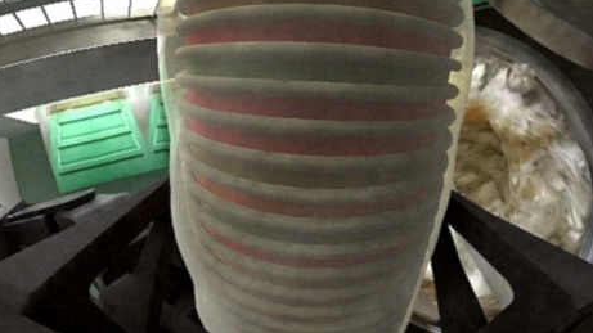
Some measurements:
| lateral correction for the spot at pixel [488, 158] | Right |
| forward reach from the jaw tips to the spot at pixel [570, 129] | 8 centimeters |
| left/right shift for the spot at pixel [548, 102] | Right 21 centimeters |
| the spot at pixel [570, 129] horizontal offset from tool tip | Right 23 centimeters |
